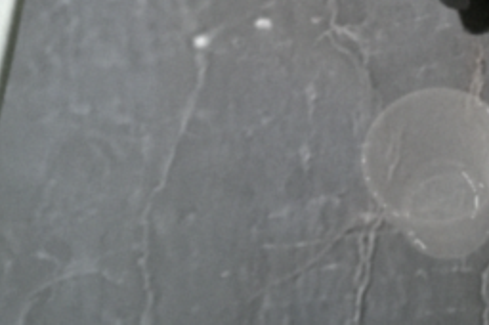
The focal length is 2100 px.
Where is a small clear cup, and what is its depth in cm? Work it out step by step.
Pixel: (426, 159)
Opposite edges: (409, 242), (460, 90)
Apparent size = sqrt((460 - 409)^2 + (242 - 90)^2) = 160 px
Physical size ≈ 4.9 cm
Depth = focal length * physical size / apparent size = 2100 * 4.9 / 160 = 64.3 cm
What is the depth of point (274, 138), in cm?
68.6
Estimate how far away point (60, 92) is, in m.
0.700
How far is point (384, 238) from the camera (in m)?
0.665
